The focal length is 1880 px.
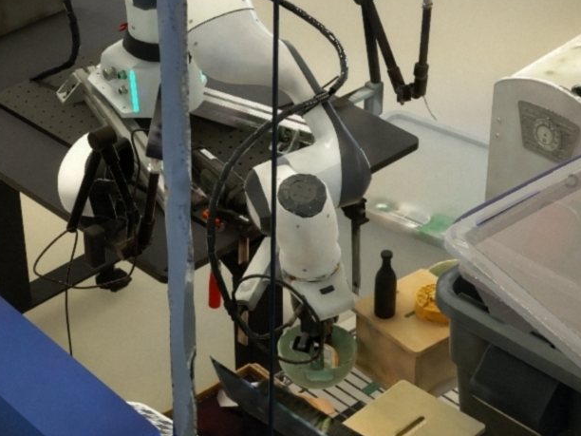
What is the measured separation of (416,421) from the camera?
8.472 ft

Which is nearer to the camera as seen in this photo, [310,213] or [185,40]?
[185,40]

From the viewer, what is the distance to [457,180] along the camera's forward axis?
4.149 m

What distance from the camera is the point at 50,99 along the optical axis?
3.420 meters

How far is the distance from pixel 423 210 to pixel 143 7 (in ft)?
4.557

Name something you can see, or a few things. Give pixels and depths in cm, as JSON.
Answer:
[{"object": "blue plastic bin", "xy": [41, 410], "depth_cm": 201.2}]

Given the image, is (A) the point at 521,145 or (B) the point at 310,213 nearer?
(B) the point at 310,213

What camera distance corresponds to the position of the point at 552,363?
2425 mm

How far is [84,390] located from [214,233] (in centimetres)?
63.7

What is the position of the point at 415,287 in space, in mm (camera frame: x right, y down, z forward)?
(188, 104, 2833)

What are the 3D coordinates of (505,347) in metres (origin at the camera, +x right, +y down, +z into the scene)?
(0.283, 0.170, 2.480)

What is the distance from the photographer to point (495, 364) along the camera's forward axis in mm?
2488

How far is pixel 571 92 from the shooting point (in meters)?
3.211

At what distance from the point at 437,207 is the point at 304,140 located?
846 mm

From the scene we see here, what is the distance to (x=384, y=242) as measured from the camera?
4070 millimetres

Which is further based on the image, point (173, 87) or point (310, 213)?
point (310, 213)

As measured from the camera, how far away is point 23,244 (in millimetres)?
3976

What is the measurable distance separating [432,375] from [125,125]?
81.3 centimetres
